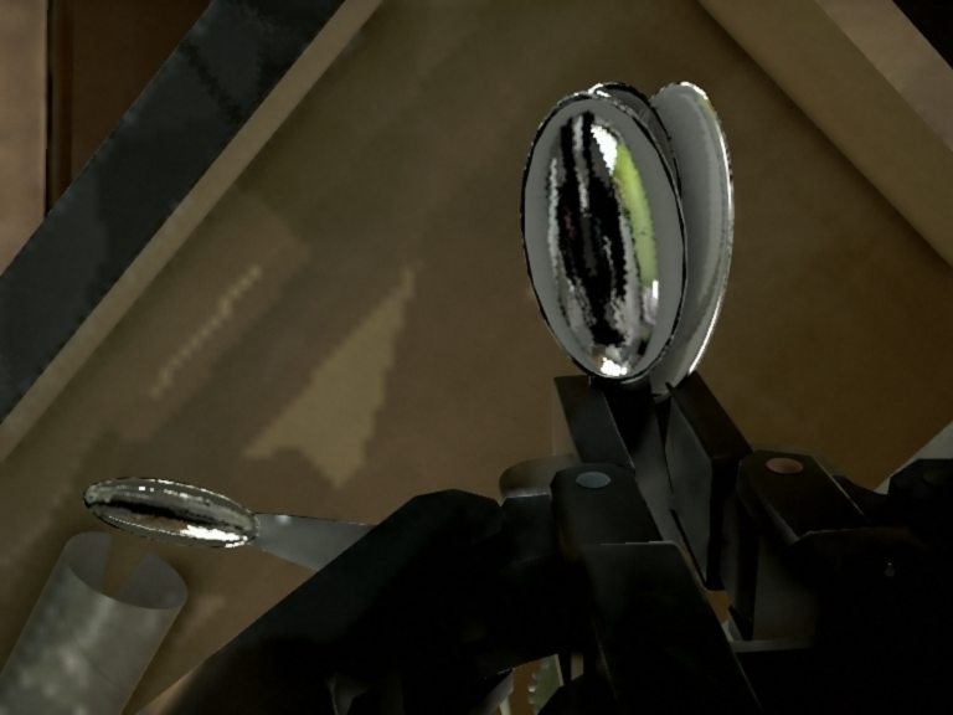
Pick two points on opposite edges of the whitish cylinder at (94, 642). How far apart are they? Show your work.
True size ≈ 4.6 cm
Edge pixels: (32, 611), (146, 668)
Size in pixels = √((146 - 32)² + (668 - 611)²) = 127 px
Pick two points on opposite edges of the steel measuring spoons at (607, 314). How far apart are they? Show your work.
True size ≈ 2.8 cm
Edge pixels: (541, 313), (718, 316)
Size in pixels = √((718 - 541)² + (316 - 313)²) = 177 px
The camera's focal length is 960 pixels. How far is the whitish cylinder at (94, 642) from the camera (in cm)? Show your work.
Distance = focal length × true size / size in pixels = 960 × 4.6 / 127 = 34.8 cm
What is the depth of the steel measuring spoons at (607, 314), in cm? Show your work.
Distance = focal length × true size / size in pixels = 960 × 2.8 / 177 = 15.2 cm
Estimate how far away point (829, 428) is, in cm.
36.8
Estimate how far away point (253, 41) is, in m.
0.190
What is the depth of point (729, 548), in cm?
13.3
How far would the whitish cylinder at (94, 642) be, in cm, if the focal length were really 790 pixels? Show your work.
Distance = focal length × true size / size in pixels = 790 × 4.6 / 127 = 28.6 cm
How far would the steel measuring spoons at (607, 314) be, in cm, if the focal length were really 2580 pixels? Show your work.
Distance = focal length × true size / size in pixels = 2580 × 2.8 / 177 = 40.8 cm
